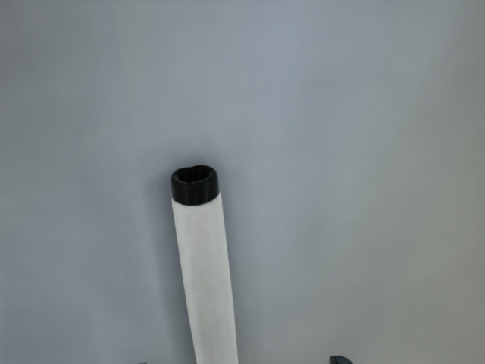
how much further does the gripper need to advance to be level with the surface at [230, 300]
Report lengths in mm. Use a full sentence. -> Along the tool axis, the surface at [230, 300] sits beyond the tool tip by 11 millimeters.
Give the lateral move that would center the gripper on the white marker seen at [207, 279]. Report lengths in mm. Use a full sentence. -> To line the gripper up with the white marker seen at [207, 279], it needs to move 6 millimeters to the left.
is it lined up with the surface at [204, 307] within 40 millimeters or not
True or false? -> true
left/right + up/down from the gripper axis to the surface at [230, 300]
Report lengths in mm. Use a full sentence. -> Before approaching the surface at [230, 300], the arm must first move 1 millimeter to the left and 15 millimeters up.
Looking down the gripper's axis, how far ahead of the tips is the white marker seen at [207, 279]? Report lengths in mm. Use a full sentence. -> Along the gripper's pointing direction, the white marker seen at [207, 279] lies ahead of the fingertips by 6 millimeters.
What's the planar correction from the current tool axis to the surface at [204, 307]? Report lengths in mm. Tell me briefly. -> You'd move 7 millimeters to the left and 16 millimeters up.
